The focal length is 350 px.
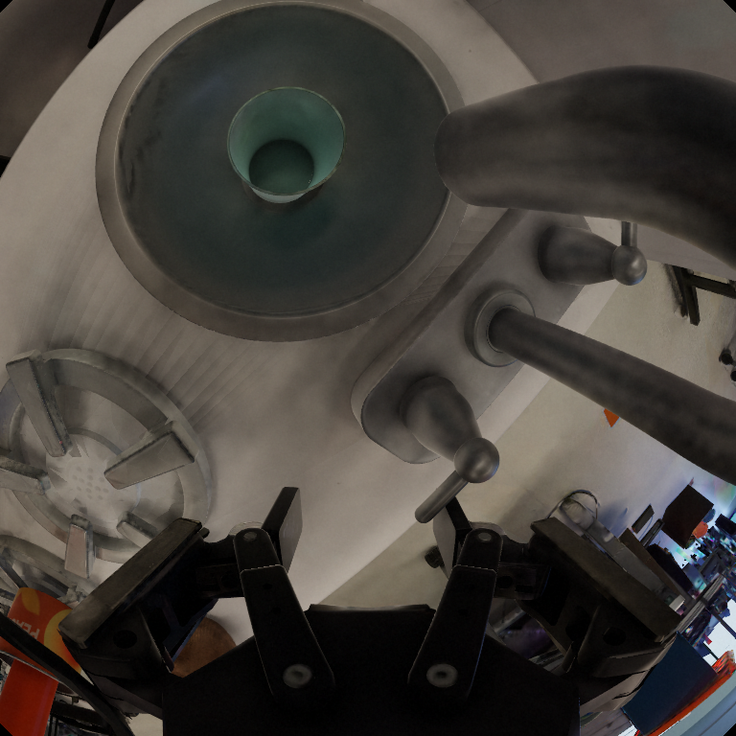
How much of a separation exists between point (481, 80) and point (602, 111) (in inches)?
6.21

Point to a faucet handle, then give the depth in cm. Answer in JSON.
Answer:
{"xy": [572, 248], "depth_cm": 12.8}

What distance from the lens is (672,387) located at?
0.068 meters

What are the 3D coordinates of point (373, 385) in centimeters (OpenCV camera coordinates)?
(0.2, 0.8, 15.0)

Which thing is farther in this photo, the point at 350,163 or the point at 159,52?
the point at 350,163

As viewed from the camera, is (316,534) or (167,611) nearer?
(167,611)

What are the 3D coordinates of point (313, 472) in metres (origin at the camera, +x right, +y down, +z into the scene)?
(-0.028, 0.054, 0.176)

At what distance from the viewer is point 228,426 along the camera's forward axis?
0.506ft

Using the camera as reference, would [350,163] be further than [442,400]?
Yes

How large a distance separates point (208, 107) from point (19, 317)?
0.456 feet

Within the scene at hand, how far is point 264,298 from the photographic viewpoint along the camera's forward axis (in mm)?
154

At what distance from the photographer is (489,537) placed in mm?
96

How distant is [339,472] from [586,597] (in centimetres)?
13.5

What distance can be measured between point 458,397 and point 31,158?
0.722 ft

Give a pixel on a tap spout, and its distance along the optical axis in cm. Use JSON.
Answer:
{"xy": [606, 149], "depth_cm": 2.4}

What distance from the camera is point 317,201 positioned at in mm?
185

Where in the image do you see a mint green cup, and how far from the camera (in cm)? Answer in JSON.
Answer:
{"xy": [270, 146], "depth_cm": 16.4}

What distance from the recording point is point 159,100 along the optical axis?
0.346 feet

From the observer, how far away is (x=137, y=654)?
44 millimetres

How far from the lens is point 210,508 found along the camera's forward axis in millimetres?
167
